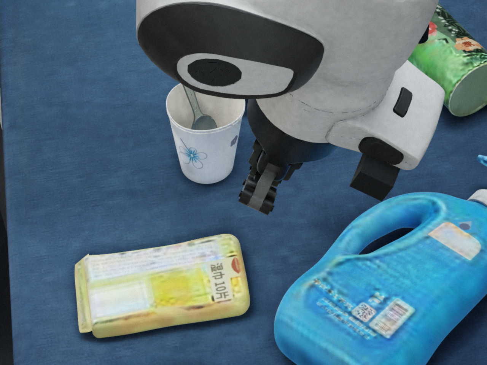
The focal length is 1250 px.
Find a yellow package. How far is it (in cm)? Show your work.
Location: (174, 282)
Opposite edges: (76, 298), (246, 273)
Span in the image = √((246 − 76)² + (298 − 273)²) = 172 px
Actual span ≈ 15.3 cm
Distance = focal length × actual span ÷ span in the image = 1250 × 15.3 ÷ 172 = 111.2 cm
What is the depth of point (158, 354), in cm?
108.7
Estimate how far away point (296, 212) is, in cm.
118.4
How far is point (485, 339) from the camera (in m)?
1.089
